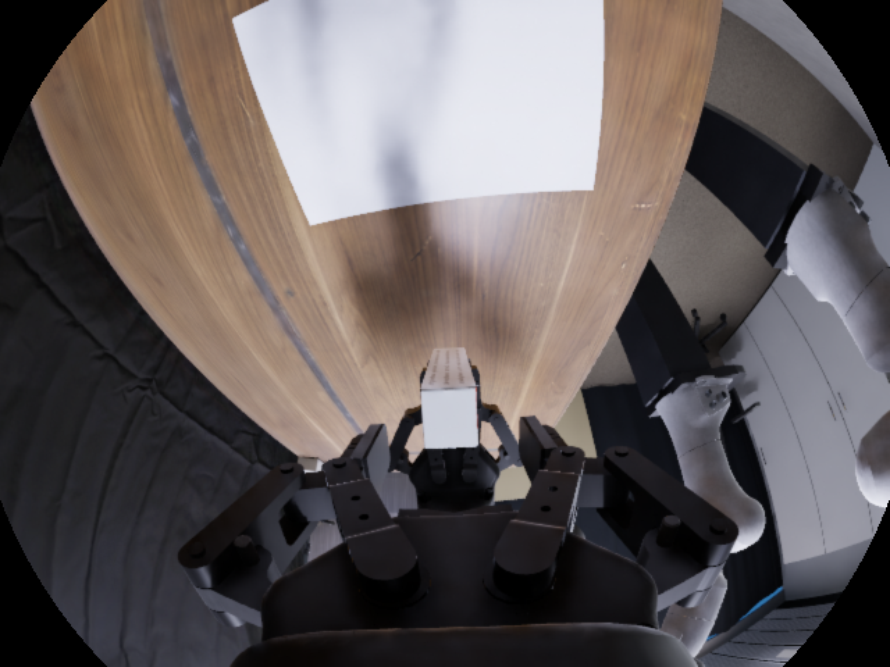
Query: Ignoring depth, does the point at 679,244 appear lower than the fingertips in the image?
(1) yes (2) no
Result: (2) no
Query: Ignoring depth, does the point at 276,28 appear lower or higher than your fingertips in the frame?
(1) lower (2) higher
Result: (2) higher
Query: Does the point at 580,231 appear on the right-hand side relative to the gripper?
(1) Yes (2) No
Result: (1) Yes
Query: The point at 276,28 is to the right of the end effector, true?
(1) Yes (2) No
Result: (2) No
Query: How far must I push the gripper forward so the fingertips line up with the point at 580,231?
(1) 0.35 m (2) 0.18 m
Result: (2) 0.18 m
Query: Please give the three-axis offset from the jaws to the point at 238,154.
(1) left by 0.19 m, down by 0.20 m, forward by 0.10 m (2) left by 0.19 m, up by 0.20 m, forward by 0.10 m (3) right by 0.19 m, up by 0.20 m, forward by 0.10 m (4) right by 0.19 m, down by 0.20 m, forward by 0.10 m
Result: (2) left by 0.19 m, up by 0.20 m, forward by 0.10 m
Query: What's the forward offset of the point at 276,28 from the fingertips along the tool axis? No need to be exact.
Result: 0.03 m
